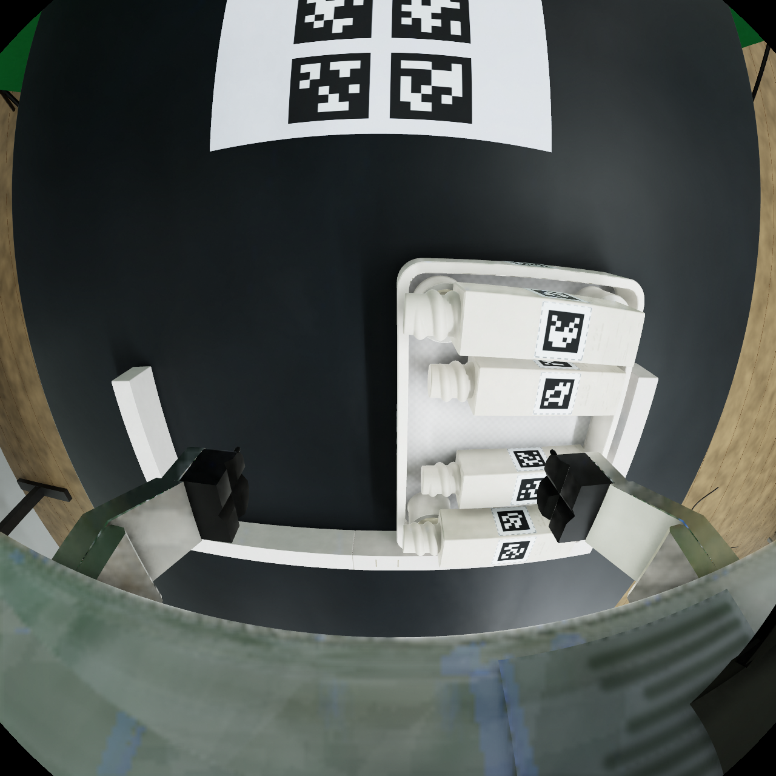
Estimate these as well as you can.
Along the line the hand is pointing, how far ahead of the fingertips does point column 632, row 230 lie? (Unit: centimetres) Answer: approximately 14.5 centimetres
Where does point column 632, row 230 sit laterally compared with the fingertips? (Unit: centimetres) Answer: right: 16.0 centimetres
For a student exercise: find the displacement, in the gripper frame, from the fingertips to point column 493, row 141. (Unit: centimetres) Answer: right: 5.7 centimetres, up: 12.0 centimetres, forward: 14.4 centimetres
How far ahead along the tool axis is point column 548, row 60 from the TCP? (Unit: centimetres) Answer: approximately 14.4 centimetres
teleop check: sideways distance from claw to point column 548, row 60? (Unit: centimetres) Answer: right: 9.6 centimetres
